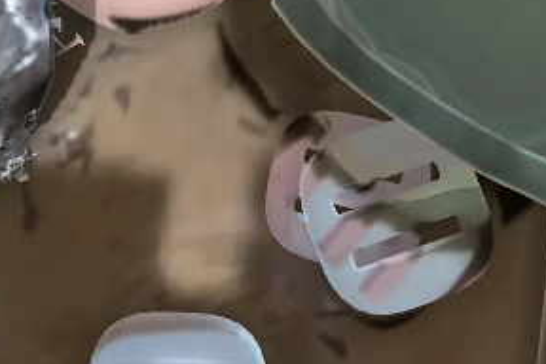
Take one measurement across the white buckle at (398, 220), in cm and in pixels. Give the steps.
Real size ≈ 4.4 cm
Edge pixels: (366, 129), (428, 302)
Size in pixels = √((428 − 366)² + (302 − 129)²) = 184 px
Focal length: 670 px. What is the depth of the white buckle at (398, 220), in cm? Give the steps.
Depth = focal length × real size ÷ size in pixels = 670 × 4.4 ÷ 184 = 16.0 cm
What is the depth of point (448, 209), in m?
0.16
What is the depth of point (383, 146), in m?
0.17
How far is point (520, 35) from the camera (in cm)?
17.1
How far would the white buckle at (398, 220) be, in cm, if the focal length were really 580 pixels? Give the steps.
Depth = focal length × real size ÷ size in pixels = 580 × 4.4 ÷ 184 = 13.9 cm
